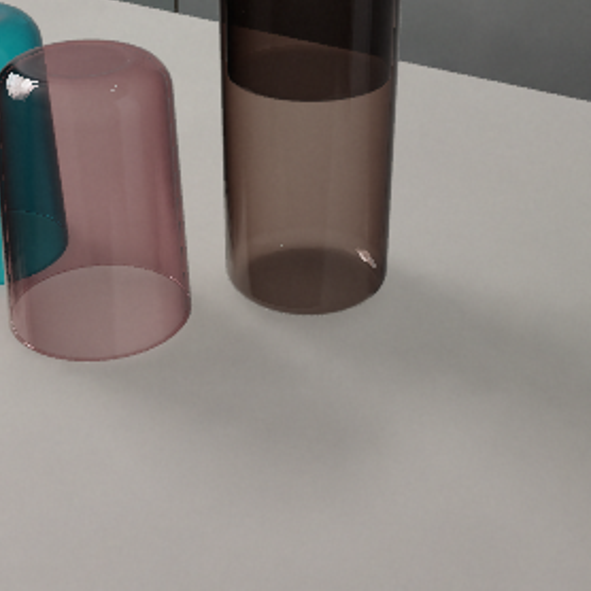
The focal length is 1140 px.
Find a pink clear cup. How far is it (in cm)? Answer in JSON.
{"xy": [122, 298], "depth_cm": 39.8}
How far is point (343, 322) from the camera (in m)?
0.429
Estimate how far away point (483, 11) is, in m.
0.814
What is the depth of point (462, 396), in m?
0.387
